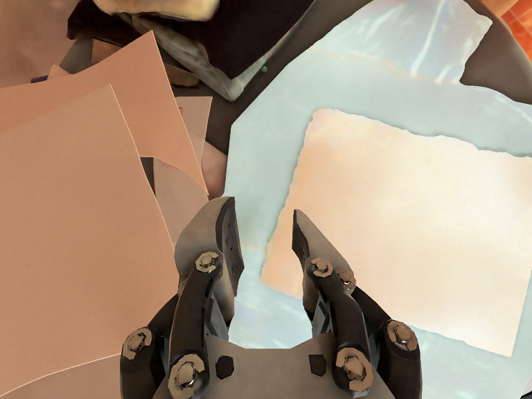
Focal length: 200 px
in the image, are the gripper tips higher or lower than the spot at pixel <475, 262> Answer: higher
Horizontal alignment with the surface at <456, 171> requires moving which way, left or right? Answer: right
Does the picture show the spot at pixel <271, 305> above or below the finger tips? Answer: below
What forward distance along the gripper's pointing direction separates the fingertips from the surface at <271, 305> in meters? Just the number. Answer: 0.011
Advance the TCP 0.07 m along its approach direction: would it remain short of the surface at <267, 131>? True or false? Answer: true
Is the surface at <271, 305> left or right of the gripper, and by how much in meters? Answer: 0.007 right
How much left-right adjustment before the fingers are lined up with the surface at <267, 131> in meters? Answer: 0.005 right
